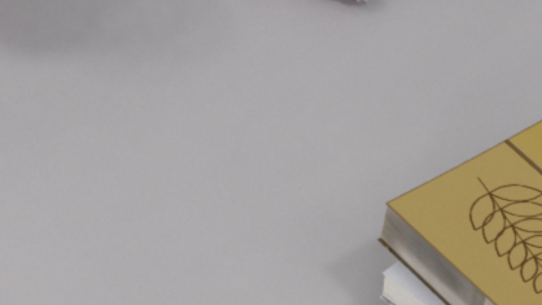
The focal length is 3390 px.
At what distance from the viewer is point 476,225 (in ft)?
5.578

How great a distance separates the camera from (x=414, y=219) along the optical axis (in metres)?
1.698

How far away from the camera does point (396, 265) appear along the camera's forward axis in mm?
1720

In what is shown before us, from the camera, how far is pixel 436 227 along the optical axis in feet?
5.564

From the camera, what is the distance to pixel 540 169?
1.733 meters

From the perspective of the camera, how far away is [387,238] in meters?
1.724

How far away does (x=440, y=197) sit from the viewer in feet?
5.615

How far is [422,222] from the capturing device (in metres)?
1.697
